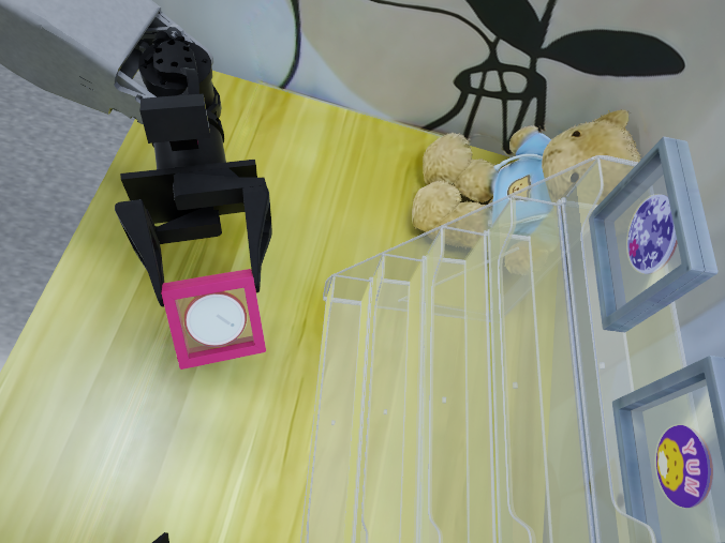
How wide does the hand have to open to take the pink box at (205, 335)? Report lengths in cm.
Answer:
6.7 centimeters
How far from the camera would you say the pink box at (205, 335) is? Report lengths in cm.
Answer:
46.3 centimeters
